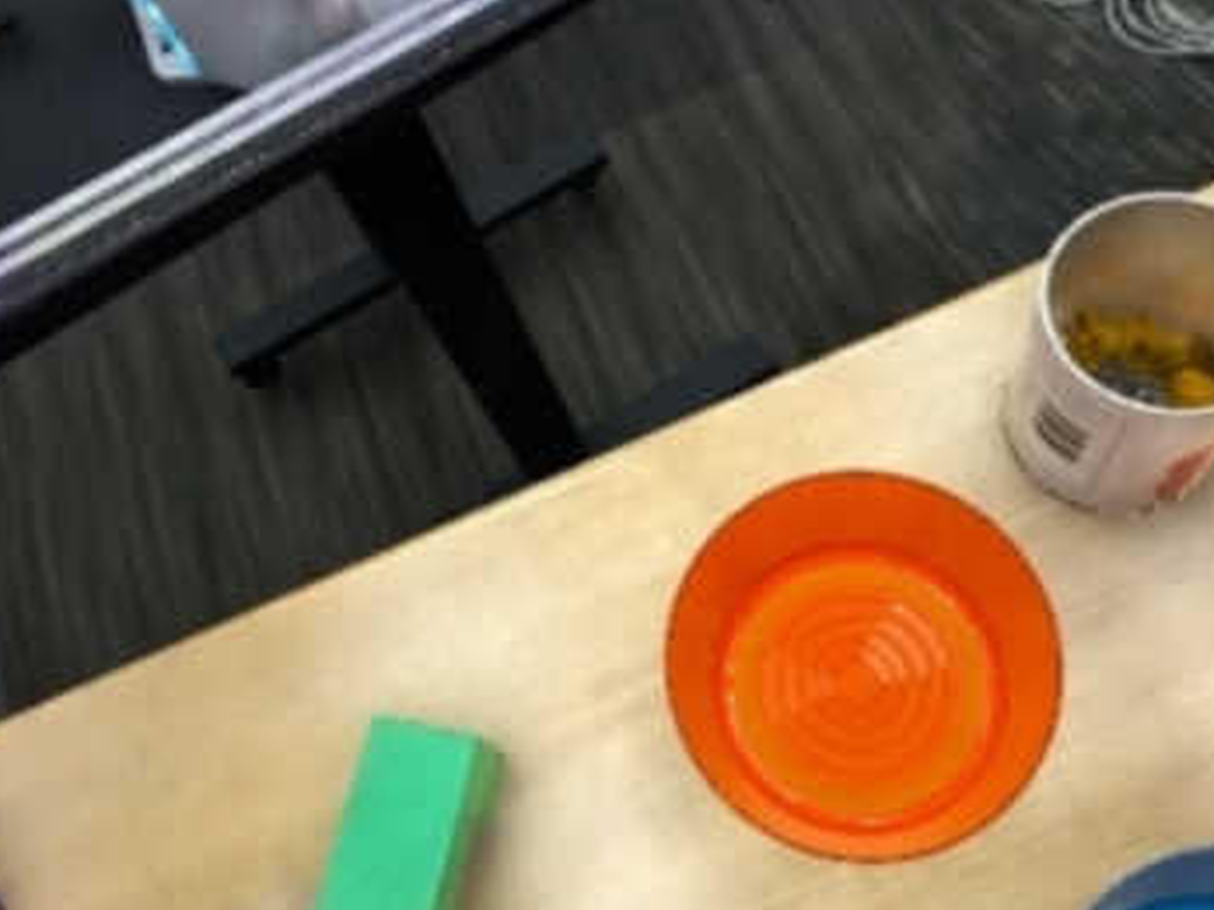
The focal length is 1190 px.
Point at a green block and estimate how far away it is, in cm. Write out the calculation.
Pixel: (390, 806)
Edge pixels: (336, 835), (461, 867)
Apparent size = √((461 − 336)² + (867 − 835)²) = 129 px
Real size ≈ 4.0 cm
Depth = focal length × real size ÷ apparent size = 1190 × 4.0 ÷ 129 = 36.9 cm
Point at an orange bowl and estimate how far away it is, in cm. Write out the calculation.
Pixel: (855, 684)
Edge pixels: (664, 666), (1062, 666)
Apparent size = 1062 − 664 = 398 px
Real size ≈ 12.2 cm
Depth = focal length × real size ÷ apparent size = 1190 × 12.2 ÷ 398 = 36.5 cm
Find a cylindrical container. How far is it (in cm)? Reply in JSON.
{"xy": [1124, 425], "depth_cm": 35.6}
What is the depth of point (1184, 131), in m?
1.635
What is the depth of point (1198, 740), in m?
0.386
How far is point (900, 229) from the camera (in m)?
1.633
